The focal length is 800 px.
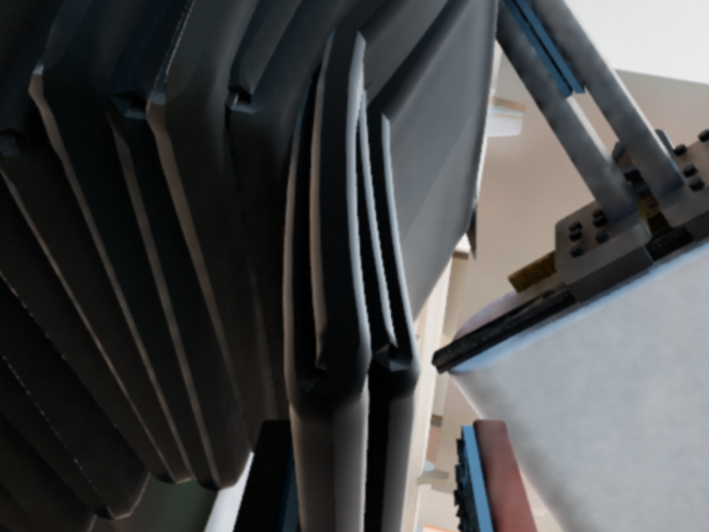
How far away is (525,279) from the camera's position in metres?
0.266

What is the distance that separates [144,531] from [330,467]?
0.505 meters

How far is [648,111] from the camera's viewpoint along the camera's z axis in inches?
37.11

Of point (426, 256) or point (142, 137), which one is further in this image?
point (426, 256)

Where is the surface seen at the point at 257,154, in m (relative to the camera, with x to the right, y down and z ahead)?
(-0.014, -0.016, 0.118)

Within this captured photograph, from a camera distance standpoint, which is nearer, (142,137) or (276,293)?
(142,137)

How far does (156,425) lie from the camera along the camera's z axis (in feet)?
0.612

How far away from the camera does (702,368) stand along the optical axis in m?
0.224

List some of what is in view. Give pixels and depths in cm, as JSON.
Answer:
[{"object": "folded black towel", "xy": [360, 224], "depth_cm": 11.1}]

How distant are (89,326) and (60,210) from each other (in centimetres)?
3.4

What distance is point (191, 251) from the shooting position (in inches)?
5.20

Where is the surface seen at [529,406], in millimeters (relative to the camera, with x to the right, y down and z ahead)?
(53, 43, 242)

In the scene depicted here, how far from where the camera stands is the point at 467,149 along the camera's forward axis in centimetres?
22.0

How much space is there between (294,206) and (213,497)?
64.0 cm

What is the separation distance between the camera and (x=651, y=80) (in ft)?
2.974

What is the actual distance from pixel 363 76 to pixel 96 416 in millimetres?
99

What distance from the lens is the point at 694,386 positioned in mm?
226

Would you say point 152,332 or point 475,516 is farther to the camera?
point 152,332
